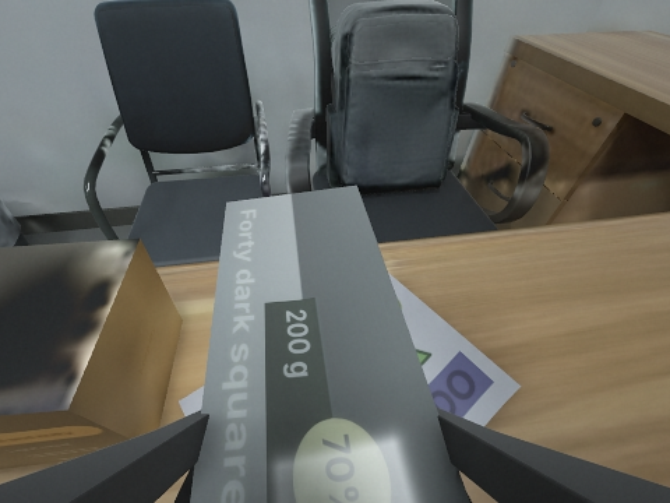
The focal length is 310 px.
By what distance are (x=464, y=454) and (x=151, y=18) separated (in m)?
1.150

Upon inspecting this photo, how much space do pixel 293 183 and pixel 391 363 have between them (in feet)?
2.120

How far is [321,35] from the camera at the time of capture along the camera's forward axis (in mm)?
810

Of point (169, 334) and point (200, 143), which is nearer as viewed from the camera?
point (169, 334)

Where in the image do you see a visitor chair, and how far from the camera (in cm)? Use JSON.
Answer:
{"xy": [187, 55], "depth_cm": 87.8}

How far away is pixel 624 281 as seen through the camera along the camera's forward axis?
0.315m

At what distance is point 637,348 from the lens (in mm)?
266

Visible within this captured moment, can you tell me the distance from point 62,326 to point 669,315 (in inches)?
17.48

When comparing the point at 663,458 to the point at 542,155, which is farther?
the point at 542,155

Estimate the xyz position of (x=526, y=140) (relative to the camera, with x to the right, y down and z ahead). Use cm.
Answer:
(46.9, -27.5, 81.1)

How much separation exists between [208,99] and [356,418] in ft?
3.502

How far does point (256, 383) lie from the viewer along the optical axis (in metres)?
0.089

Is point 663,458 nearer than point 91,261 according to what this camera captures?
No

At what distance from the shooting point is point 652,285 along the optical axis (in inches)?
12.32

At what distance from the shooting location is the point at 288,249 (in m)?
0.126

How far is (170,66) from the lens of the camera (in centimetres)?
88.1

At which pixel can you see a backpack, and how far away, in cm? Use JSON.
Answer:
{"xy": [394, 108], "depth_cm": 82.1}

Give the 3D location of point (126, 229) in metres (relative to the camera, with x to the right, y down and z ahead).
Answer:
(-0.996, -0.104, 1.422)

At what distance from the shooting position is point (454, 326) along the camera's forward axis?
270mm
